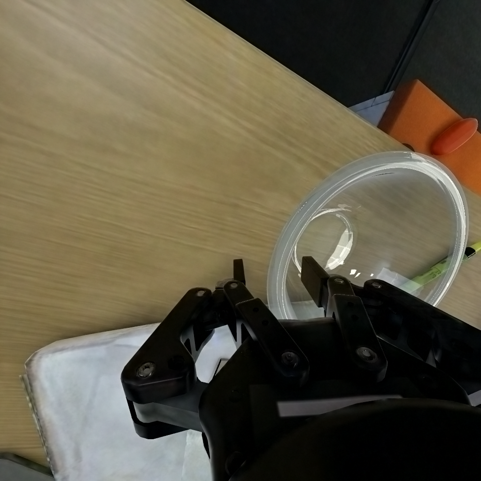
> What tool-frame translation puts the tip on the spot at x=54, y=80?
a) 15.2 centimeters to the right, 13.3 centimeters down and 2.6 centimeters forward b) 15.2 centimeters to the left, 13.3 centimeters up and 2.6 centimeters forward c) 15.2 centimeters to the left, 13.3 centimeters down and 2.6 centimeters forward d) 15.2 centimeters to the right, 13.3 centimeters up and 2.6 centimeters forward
b) 15.2 centimeters to the left, 13.3 centimeters up and 2.6 centimeters forward
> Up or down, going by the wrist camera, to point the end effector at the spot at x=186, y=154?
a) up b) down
a) up
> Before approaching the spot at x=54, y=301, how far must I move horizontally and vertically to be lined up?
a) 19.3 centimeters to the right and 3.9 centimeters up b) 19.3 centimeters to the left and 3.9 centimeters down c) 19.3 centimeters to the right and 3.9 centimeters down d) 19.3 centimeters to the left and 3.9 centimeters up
b) 19.3 centimeters to the left and 3.9 centimeters down
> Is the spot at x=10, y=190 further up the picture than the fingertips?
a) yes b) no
a) yes
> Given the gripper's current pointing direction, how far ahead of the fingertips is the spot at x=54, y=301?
1.8 centimeters
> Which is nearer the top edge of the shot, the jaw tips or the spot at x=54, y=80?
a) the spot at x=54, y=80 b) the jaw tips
a) the spot at x=54, y=80
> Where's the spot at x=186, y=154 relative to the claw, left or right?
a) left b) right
a) left
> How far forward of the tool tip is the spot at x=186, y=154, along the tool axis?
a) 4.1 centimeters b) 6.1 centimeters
a) 4.1 centimeters
